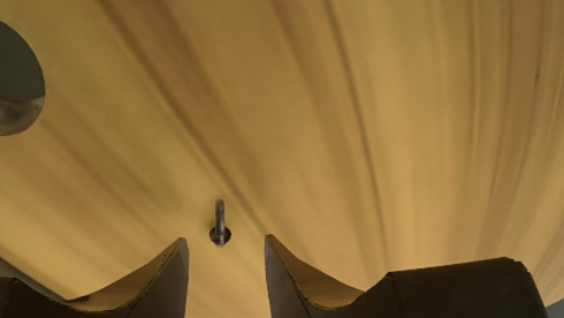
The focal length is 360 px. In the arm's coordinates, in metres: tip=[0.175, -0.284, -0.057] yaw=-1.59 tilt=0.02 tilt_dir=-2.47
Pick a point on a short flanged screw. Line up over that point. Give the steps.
Short flanged screw: at (220, 235)
Where the gripper would land: (223, 207)
Error right in the image ≈ -0.003 m
Error up in the image ≈ -0.016 m
Image right, in the arm's axes = (cos(yaw), sin(yaw)) = (cos(-1.59), sin(-1.59)) = (-0.019, -1.000)
Image up, in the arm's axes = (-sin(yaw), cos(yaw)) = (1.000, -0.019)
Move = error right × image right + error up × image up = -0.003 × (-0.019, -1.000) + (-0.016) × (1.000, -0.019) = (-0.016, 0.003) m
Target = tip + move = (0.175, -0.284) + (-0.016, 0.003) = (0.159, -0.281) m
Length of the move = √((-0.016)² + 0.003²) = 0.016 m
Already lined up (within 0.02 m)? 0.016 < 0.02, so yes
